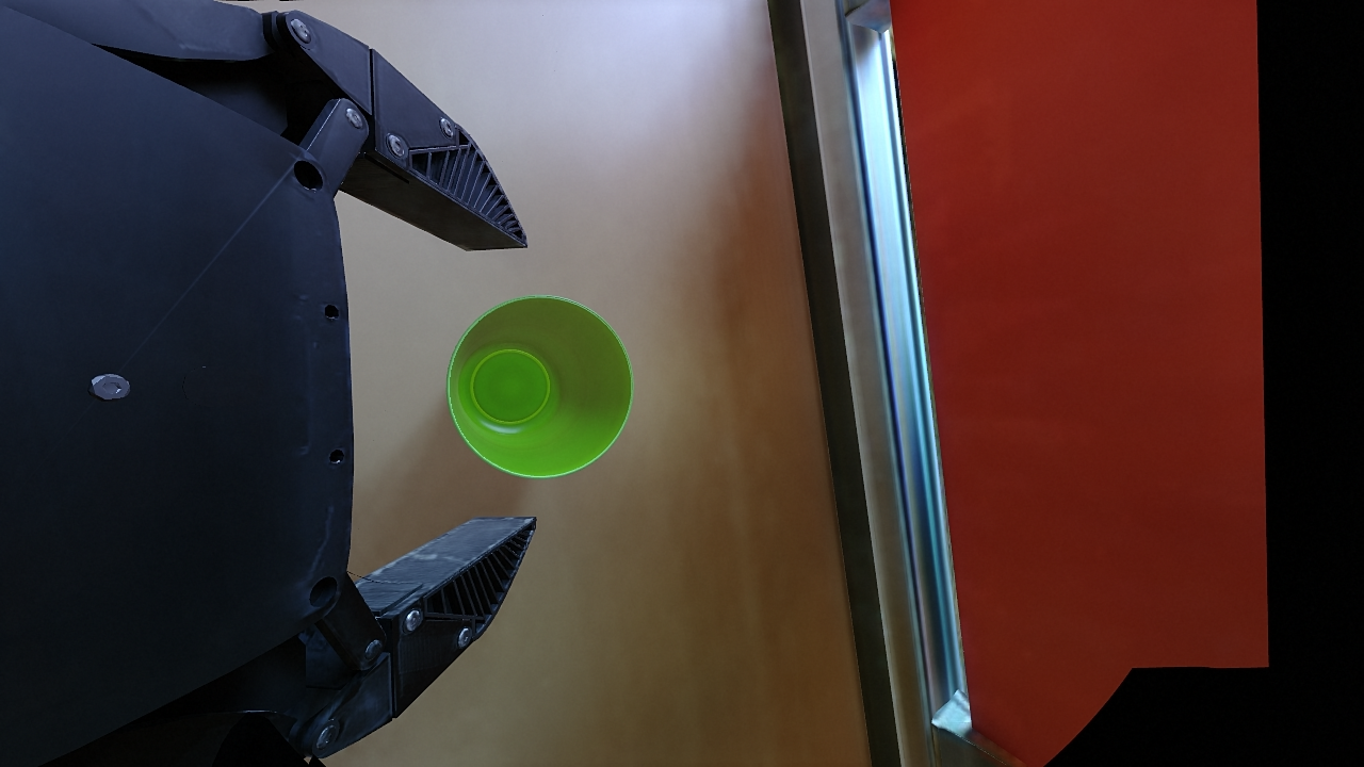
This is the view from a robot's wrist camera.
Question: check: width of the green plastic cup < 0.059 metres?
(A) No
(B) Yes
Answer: (A) No

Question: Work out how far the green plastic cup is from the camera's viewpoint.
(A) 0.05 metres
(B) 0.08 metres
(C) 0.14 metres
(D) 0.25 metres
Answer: (D) 0.25 metres

